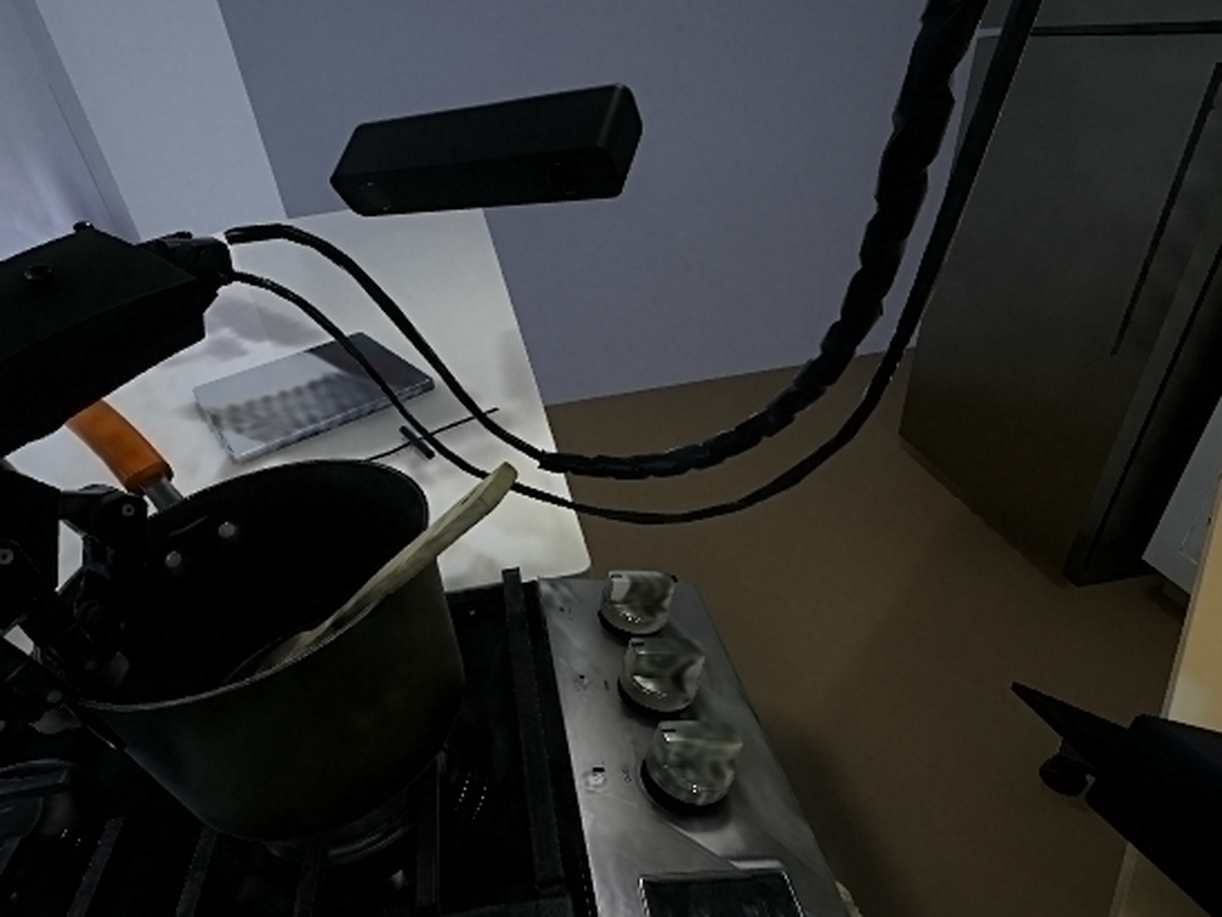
> the depth at the shut laptop at <297, 393>?
Close to 90.5 centimeters.
> Which is more close to camera, the wooden cooking spoon or the range knob at <703, 766>?
It's the wooden cooking spoon.
> I'm about to grab the range knob at <703, 766>. How wide is it?
5.3 centimeters wide.
